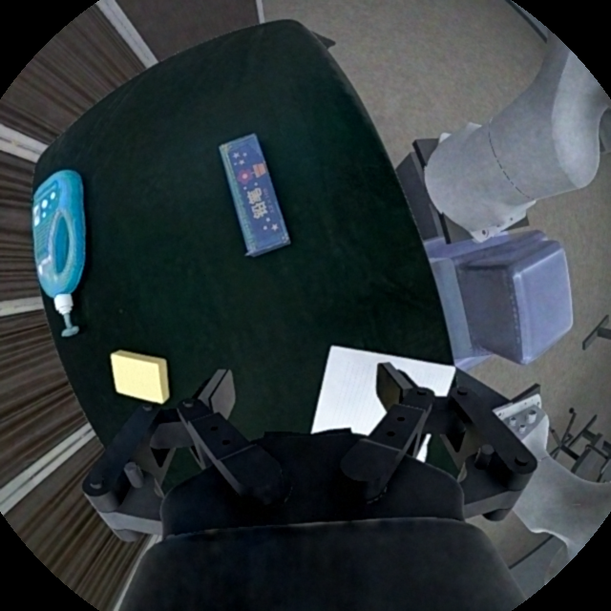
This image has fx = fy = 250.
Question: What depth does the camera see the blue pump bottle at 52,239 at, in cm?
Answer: 26.4cm

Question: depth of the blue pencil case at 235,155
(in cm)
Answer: 29.1cm

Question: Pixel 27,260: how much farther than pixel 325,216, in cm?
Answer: 13.4cm

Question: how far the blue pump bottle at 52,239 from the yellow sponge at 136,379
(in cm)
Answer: 28.6cm

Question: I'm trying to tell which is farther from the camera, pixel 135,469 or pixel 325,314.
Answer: Pixel 325,314

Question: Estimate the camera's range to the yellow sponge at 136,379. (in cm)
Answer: 32.6cm

